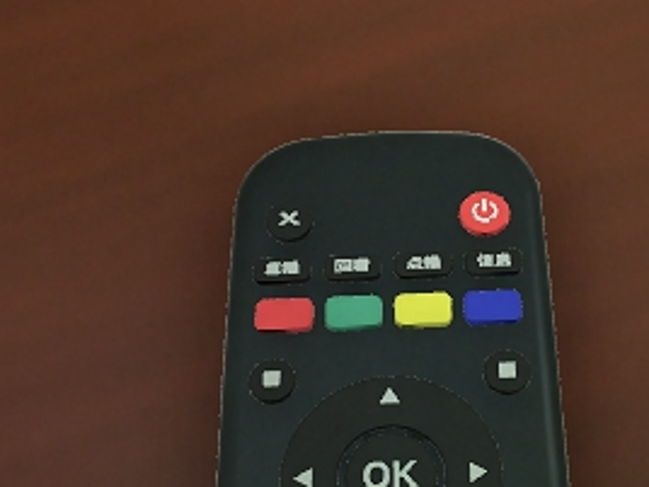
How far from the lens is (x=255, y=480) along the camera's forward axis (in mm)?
130

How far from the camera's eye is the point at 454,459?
0.127 m

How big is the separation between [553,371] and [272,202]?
4.5 cm

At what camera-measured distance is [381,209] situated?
149 millimetres

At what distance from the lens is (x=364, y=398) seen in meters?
0.133

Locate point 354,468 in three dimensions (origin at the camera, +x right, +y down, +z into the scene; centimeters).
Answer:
(0.3, 2.6, 12.8)

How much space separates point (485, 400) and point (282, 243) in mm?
35

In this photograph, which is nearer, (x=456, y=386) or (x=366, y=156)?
(x=456, y=386)

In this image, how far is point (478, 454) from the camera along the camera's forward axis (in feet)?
0.418

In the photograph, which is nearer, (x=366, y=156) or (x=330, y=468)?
(x=330, y=468)

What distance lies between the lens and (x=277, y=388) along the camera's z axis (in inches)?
5.30

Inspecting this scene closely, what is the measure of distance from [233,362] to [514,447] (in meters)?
0.036

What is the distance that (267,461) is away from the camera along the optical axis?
0.429ft

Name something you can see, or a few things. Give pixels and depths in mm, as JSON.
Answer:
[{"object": "black remote control", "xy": [383, 468], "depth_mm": 127}]

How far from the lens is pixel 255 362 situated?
0.138 metres

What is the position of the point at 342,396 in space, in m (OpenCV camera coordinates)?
(0.002, 0.018, 0.133)

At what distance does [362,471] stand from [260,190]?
4.4cm

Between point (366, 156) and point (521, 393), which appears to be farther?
point (366, 156)
